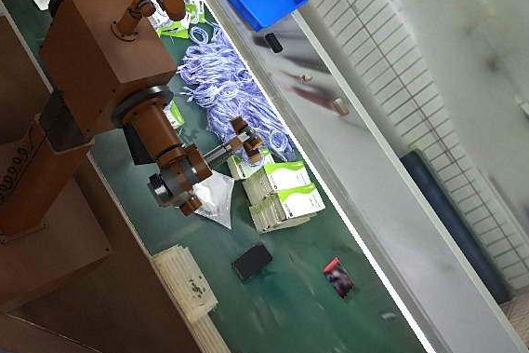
Find the distance between the black phone and the camera. [feet]
7.3 ft
Is the black phone more than 0.17 ft in width?
Yes
